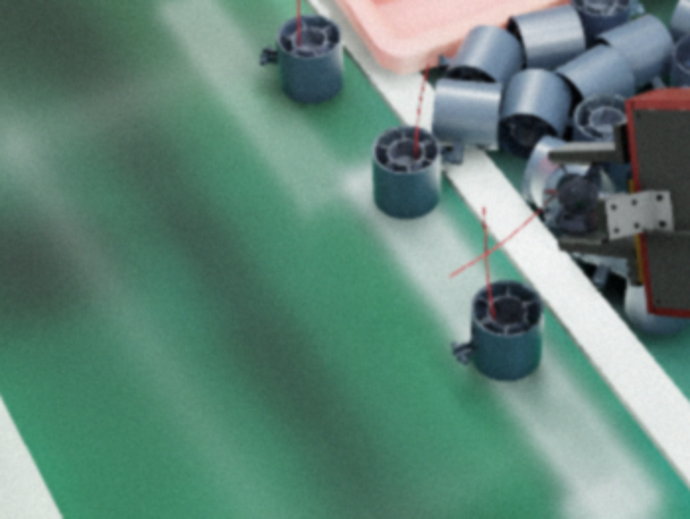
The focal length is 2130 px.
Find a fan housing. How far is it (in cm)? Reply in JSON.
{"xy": [399, 200], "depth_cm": 166.3}
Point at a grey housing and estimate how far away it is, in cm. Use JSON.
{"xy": [586, 216], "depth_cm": 151.2}
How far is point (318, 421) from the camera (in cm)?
153.4
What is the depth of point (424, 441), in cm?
152.5
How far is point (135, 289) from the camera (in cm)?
161.6
